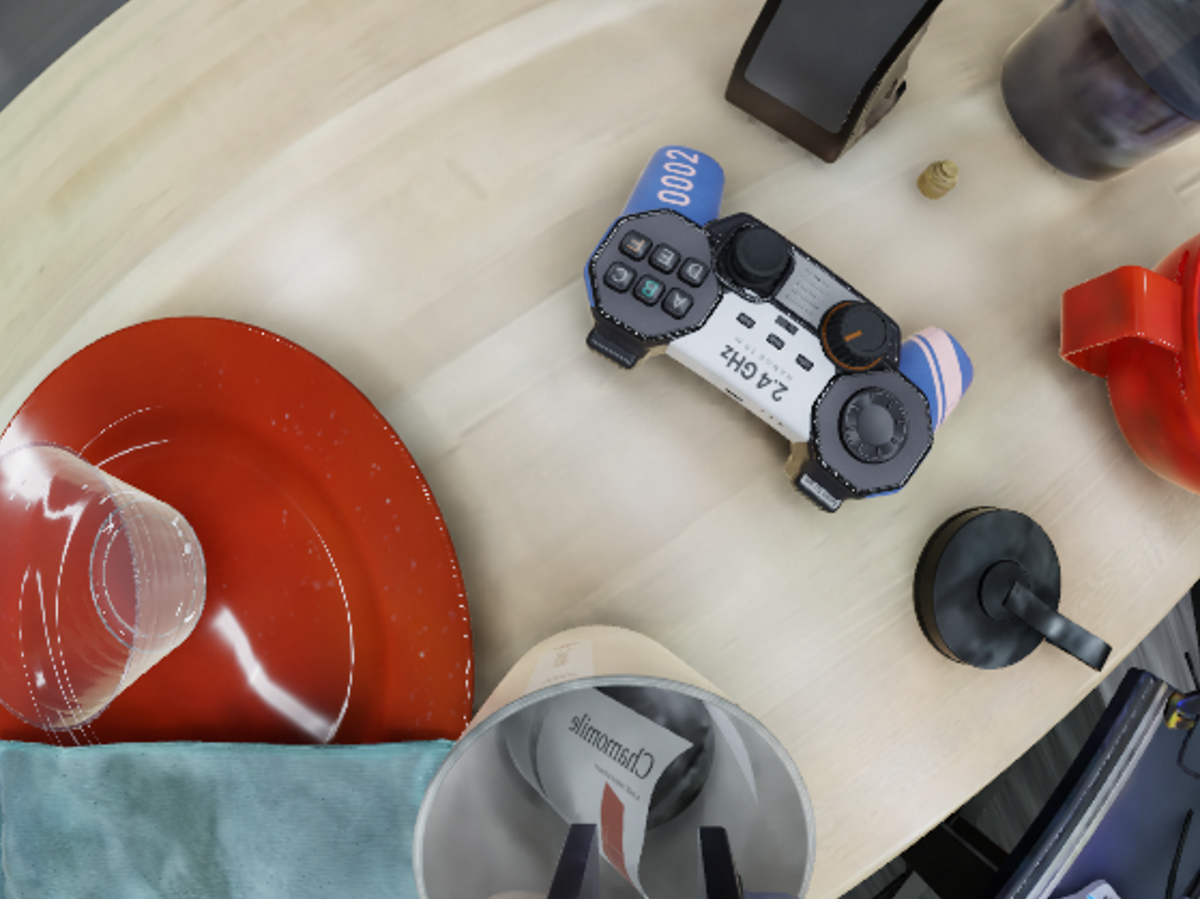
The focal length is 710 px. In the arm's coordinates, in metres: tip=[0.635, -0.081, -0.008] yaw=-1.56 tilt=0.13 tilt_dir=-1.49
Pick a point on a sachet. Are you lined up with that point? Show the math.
Sachet: pixel (587, 756)
Spot straight below the gripper: (634, 798)
Error right in the image ≈ -0.012 m
Error up in the image ≈ 0.004 m
Image right, in the arm's axes = (cos(yaw), sin(yaw)) = (cos(-1.56), sin(-1.56)) = (0.011, -1.000)
Image up, in the arm's axes = (-sin(yaw), cos(yaw)) = (1.000, 0.011)
Move = error right × image right + error up × image up = -0.012 × (0.011, -1.000) + 0.004 × (1.000, 0.011) = (0.004, 0.012) m
New position = tip + move = (0.635, -0.081) + (0.004, 0.012) = (0.639, -0.069) m
Length of the move = √(0.004² + 0.012²) = 0.013 m
Lined up (within 0.02 m)? 0.013 < 0.02, so yes
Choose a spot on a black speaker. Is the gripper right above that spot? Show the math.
Black speaker: pixel (851, 43)
Spot straight below the gripper: (634, 798)
Error right in the image ≈ 0.076 m
Error up in the image ≈ 0.246 m
Image right, in the arm's axes = (cos(yaw), sin(yaw)) = (cos(-1.56), sin(-1.56)) = (0.011, -1.000)
Image up, in the arm's axes = (-sin(yaw), cos(yaw)) = (1.000, 0.011)
Move = error right × image right + error up × image up = 0.076 × (0.011, -1.000) + 0.246 × (1.000, 0.011) = (0.247, -0.073) m
New position = tip + move = (0.635, -0.081) + (0.247, -0.073) = (0.882, -0.154) m
Length of the move = √(0.247² + (-0.073)²) = 0.258 m
Lined up (within 0.02 m)? 0.258 ≥ 0.02, so no
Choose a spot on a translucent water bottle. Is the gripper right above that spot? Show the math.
Translucent water bottle: pixel (1192, 33)
Spot straight below the gripper: (634, 798)
Error right in the image ≈ 0.203 m
Error up in the image ≈ 0.263 m
Image right, in the arm's axes = (cos(yaw), sin(yaw)) = (cos(-1.56), sin(-1.56)) = (0.011, -1.000)
Image up, in the arm's axes = (-sin(yaw), cos(yaw)) = (1.000, 0.011)
Move = error right × image right + error up × image up = 0.203 × (0.011, -1.000) + 0.263 × (1.000, 0.011) = (0.265, -0.200) m
New position = tip + move = (0.635, -0.081) + (0.265, -0.200) = (0.900, -0.281) m
Length of the move = √(0.265² + (-0.200)²) = 0.332 m
Lined up (within 0.02 m)? 0.332 ≥ 0.02, so no
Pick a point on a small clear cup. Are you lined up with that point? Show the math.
Small clear cup: pixel (48, 651)
Spot straight below the gripper: (634, 798)
Error right in the image ≈ -0.218 m
Error up in the image ≈ 0.030 m
Image right, in the arm's axes = (cos(yaw), sin(yaw)) = (cos(-1.56), sin(-1.56)) = (0.011, -1.000)
Image up, in the arm's axes = (-sin(yaw), cos(yaw)) = (1.000, 0.011)
Move = error right × image right + error up × image up = -0.218 × (0.011, -1.000) + 0.030 × (1.000, 0.011) = (0.028, 0.218) m
New position = tip + move = (0.635, -0.081) + (0.028, 0.218) = (0.663, 0.137) m
Length of the move = √(0.028² + 0.218²) = 0.220 m
Lined up (within 0.02 m)? 0.220 ≥ 0.02, so no
